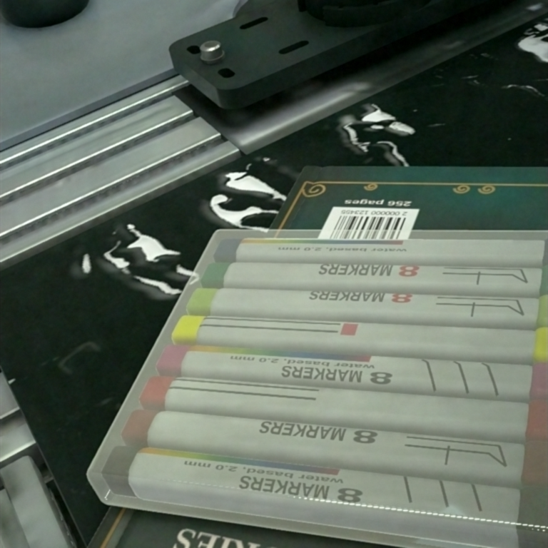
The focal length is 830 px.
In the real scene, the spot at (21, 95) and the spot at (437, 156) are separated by 24 centimetres, point to point.
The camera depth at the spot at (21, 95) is 45 centimetres.
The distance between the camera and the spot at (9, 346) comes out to 30 centimetres.
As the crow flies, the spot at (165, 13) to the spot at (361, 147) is 21 centimetres.
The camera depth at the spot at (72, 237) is 34 centimetres.
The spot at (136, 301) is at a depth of 30 centimetres.
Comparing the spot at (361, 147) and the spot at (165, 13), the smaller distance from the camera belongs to the spot at (361, 147).
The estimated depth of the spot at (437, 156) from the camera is 34 centimetres.
